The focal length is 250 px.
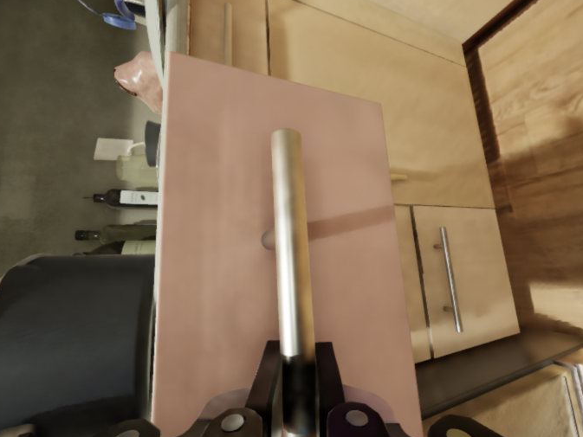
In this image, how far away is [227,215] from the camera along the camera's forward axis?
4.50 inches

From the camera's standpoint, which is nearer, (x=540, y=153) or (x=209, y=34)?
(x=209, y=34)

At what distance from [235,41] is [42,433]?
55.6 cm

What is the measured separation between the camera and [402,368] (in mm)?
130

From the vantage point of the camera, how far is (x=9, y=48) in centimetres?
82.1

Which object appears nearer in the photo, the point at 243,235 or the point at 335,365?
the point at 335,365

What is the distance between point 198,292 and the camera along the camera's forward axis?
105 millimetres

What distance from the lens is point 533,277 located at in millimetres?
617

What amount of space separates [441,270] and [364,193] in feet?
1.501

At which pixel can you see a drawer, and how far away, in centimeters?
[470,248], 53.4 centimeters

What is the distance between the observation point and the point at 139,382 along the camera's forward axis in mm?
269

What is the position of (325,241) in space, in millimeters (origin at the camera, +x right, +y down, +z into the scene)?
(18, 12, 128)

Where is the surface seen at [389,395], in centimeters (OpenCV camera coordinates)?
(5.1, 9.1, 12.4)

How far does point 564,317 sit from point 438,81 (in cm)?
66.2

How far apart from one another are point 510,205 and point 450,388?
1.888ft

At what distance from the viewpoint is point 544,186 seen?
0.596m

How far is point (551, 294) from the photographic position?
0.582 meters

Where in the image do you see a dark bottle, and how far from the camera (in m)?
(122, 202), 0.788 m

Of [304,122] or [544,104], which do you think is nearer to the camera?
[304,122]
